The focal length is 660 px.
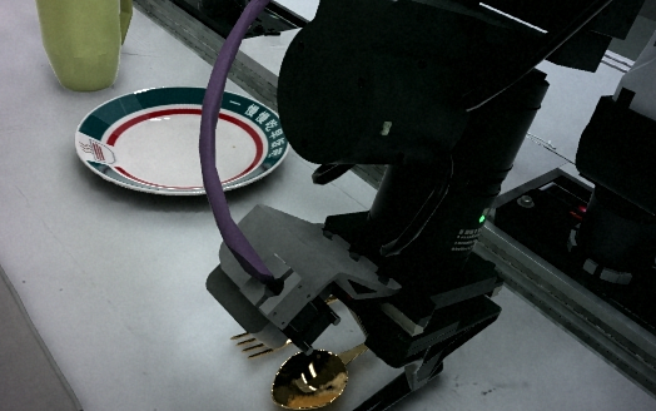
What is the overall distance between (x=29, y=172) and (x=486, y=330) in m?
0.424

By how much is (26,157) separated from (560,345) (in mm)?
498

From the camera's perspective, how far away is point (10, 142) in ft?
2.096

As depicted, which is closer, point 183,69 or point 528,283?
point 528,283

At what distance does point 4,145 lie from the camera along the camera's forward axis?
63.3 centimetres

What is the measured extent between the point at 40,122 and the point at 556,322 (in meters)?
0.530

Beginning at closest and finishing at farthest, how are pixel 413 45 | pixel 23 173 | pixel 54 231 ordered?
1. pixel 413 45
2. pixel 54 231
3. pixel 23 173

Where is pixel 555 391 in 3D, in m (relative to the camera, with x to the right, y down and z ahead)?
(0.159, 0.130, 0.457)

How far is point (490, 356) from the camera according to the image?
477 millimetres

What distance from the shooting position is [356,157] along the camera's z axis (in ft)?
0.817

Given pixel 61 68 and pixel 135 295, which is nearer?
pixel 135 295

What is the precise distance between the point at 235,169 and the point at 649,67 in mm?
363

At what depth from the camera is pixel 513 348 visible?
486mm

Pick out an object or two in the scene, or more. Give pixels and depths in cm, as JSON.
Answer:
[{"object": "spoon", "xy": [307, 384], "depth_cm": 43.9}, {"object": "light green mug", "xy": [98, 39], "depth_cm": 69.1}]

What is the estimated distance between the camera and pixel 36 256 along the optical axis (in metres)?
0.516

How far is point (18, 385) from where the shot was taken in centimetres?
41.4

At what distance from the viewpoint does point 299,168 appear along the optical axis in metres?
0.651

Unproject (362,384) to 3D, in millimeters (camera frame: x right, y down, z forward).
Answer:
(23, 121, 447)
